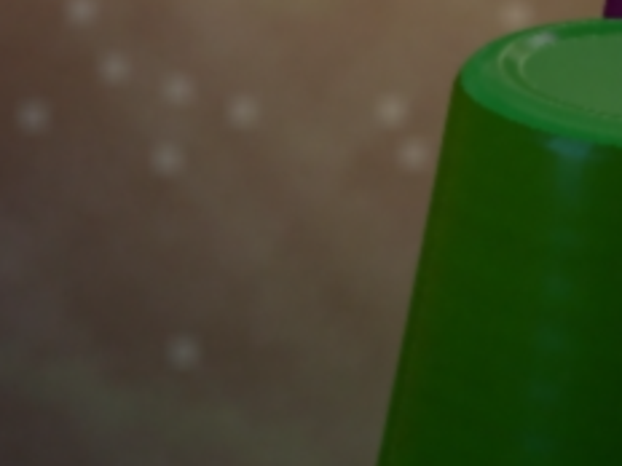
the point at column 374, row 314 depth (from camera) = 99cm.
the point at column 411, row 68 depth (from camera) = 112cm.
measured depth of the point at column 54, row 129 = 107cm.
real distance the point at column 390, row 84 to the point at column 54, row 129 = 7cm.
